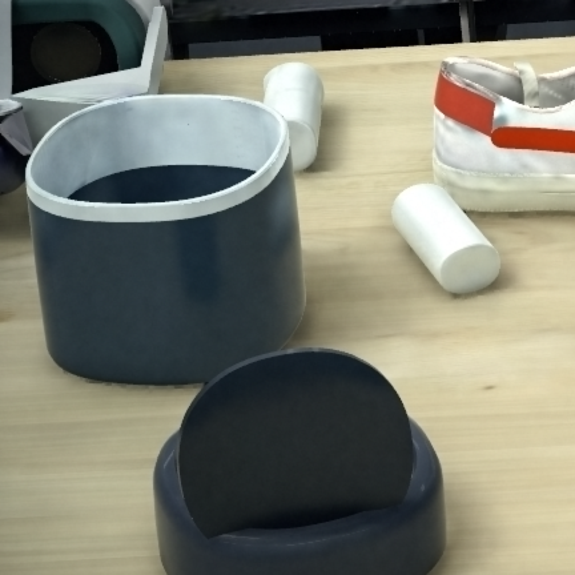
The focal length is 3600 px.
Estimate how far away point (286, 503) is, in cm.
165.3
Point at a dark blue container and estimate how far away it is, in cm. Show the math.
Location: (161, 252)
Edges: (33, 253), (299, 225)
Apparent span = √((299 - 33)² + (253 - 225)²) = 267 px
True span ≈ 13.9 cm
Depth = focal length · true span / apparent span = 3600 · 13.9 / 267 = 187.4 cm
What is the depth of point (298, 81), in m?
2.10
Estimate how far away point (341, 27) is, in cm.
232.5
